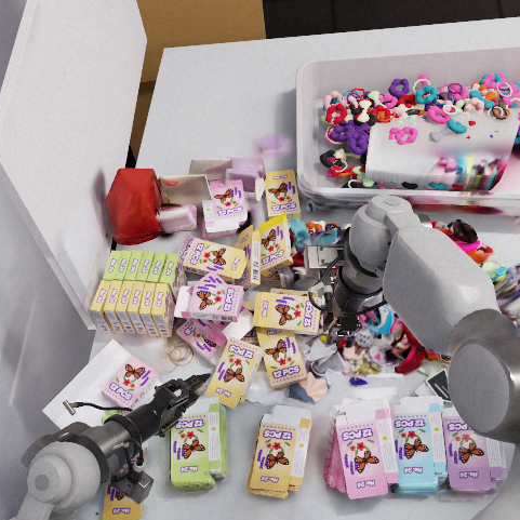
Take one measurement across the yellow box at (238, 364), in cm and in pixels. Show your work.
Real size ≈ 12.0 cm
Edges: (221, 404), (248, 342)
Size in pixels = √((248 − 221)² + (404 − 342)²) = 68 px
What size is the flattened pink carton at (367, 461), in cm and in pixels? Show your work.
Real size ≈ 15.1 cm
Edges: (358, 403), (374, 496)
Size in pixels = √((374 − 358)² + (496 − 403)²) = 94 px
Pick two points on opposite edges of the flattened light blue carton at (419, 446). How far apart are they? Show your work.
Real size ≈ 14.9 cm
Edges: (416, 396), (422, 483)
Size in pixels = √((422 − 416)² + (483 − 396)²) = 87 px
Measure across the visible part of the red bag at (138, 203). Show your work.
Real size ≈ 11.3 cm
Edges: (108, 211), (161, 198)
Size in pixels = √((161 − 108)² + (211 − 198)²) = 55 px
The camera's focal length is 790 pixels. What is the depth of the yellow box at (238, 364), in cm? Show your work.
Distance = focal length × real size / size in pixels = 790 × 12.0 / 68 = 139.4 cm
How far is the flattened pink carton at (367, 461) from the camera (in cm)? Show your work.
Distance = focal length × real size / size in pixels = 790 × 15.1 / 94 = 126.9 cm
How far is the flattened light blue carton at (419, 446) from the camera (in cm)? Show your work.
Distance = focal length × real size / size in pixels = 790 × 14.9 / 87 = 135.3 cm
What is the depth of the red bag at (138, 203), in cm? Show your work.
Distance = focal length × real size / size in pixels = 790 × 11.3 / 55 = 162.3 cm
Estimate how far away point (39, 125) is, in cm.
124.5
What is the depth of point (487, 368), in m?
0.747
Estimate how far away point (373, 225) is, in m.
1.021
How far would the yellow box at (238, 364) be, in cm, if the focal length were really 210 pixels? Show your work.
Distance = focal length × real size / size in pixels = 210 × 12.0 / 68 = 37.1 cm
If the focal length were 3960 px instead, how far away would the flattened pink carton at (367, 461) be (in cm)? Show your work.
Distance = focal length × real size / size in pixels = 3960 × 15.1 / 94 = 636.1 cm
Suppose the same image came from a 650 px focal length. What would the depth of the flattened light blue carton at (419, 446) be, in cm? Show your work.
Distance = focal length × real size / size in pixels = 650 × 14.9 / 87 = 111.3 cm
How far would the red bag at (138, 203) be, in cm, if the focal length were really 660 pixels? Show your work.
Distance = focal length × real size / size in pixels = 660 × 11.3 / 55 = 135.6 cm
